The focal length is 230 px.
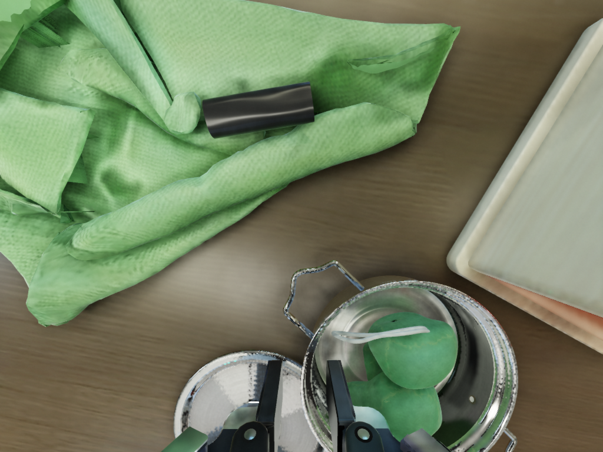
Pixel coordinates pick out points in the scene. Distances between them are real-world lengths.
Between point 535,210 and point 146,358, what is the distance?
0.219 metres

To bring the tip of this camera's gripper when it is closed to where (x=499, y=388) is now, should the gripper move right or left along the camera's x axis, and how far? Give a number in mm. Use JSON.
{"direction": "right", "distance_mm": 93}

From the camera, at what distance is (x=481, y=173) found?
126 mm

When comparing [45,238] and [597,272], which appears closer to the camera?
[597,272]

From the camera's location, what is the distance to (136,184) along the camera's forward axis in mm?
123

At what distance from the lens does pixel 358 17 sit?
0.121 meters

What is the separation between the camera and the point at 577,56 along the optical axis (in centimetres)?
11.5

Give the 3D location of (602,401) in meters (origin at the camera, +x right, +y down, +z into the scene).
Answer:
(0.181, 0.105, 0.136)

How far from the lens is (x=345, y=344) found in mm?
133

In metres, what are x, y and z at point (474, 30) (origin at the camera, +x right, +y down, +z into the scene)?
(0.092, -0.104, 0.121)

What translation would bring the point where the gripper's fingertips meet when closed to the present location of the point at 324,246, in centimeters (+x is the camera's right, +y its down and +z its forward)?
(1.2, -6.9, 1.0)

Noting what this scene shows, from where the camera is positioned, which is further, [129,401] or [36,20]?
[129,401]

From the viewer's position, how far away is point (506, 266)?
9.9 centimetres

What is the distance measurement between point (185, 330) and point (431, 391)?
13.4cm

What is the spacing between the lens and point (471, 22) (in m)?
0.120

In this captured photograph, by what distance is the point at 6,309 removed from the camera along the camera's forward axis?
135 millimetres

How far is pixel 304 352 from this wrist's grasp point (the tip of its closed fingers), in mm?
16

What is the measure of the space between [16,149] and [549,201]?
0.245 m

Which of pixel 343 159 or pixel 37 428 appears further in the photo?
pixel 37 428

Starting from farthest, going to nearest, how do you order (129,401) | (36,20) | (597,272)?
(129,401)
(36,20)
(597,272)

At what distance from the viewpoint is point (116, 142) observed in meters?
0.123

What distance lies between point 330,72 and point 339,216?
0.071 m

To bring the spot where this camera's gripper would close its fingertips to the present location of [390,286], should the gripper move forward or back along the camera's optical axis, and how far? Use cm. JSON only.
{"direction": "back", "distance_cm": 2.0}

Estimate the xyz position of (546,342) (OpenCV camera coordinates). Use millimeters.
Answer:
(145, 69, 134)

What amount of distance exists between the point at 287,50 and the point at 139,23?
7.1 centimetres

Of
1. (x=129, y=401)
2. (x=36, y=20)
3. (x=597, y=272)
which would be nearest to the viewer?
(x=597, y=272)

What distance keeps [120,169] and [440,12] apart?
191 millimetres
